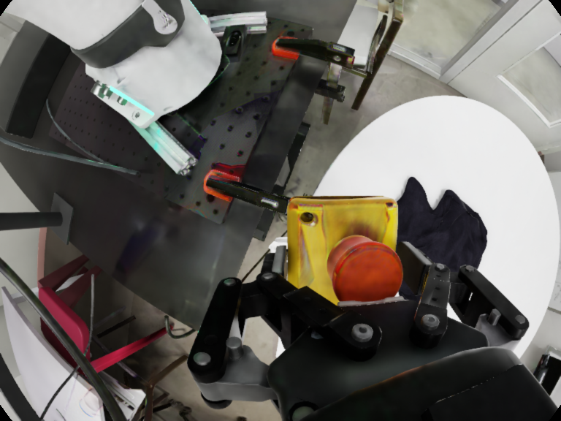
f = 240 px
Query: How far from the camera would you say the point at (226, 88) is in centimetres? Roughly is fine. Tell me briefly.
Result: That's 27 centimetres.
Query: How far from the camera would you say the point at (300, 181) is in centimetres? Roughly is fine. Tell me briefly.
Result: That's 112 centimetres.
Query: How far from the camera would you say the point at (150, 265) is in centimetres? Roughly is fine. Tell me briefly.
Result: That's 29 centimetres.
Query: How far from the camera would you say the point at (457, 82) is in centimetres? Roughly is fine. Tell me briefly.
Result: That's 98 centimetres.
Query: How far from the camera would you say the point at (234, 34) is in centimetres? Roughly is fine. Tell me briefly.
Result: That's 25 centimetres.
Query: How far from the camera would you say the point at (265, 198) is in centimetres? Roughly is fine. Tell me briefly.
Result: That's 23 centimetres.
Query: i need the depth for the point at (188, 298)
Answer in centimetres. Roughly is fine. Tell me briefly.
Result: Estimated at 29 centimetres.
Query: In the actual world, the point at (457, 82) is how far from the point at (226, 88) in centimetres? Roughly is fine. Tell me briefly.
Result: About 147 centimetres.
